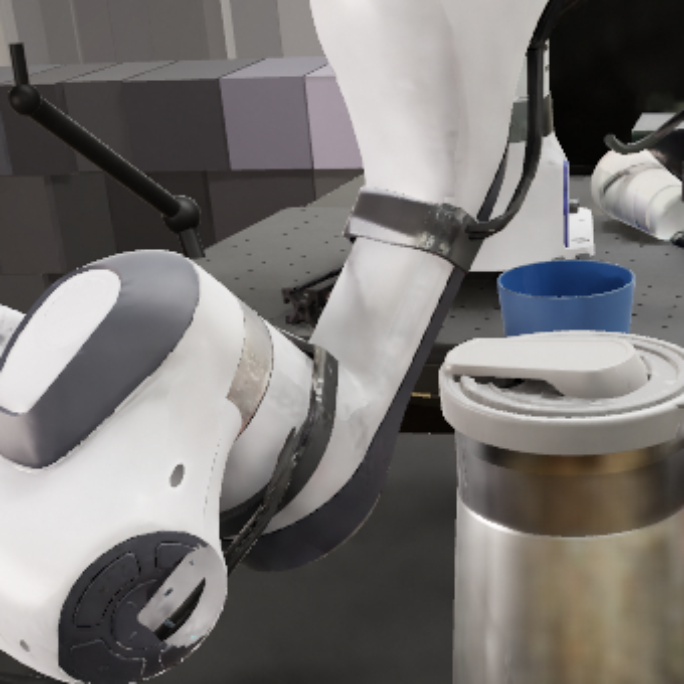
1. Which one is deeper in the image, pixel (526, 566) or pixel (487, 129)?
pixel (487, 129)
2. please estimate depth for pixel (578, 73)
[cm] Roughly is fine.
162
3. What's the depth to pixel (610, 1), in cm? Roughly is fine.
155
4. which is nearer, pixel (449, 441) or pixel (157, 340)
pixel (157, 340)
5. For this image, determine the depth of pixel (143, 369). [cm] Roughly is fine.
51
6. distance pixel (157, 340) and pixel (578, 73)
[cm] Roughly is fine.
122
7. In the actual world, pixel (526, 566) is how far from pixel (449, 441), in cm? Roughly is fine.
56
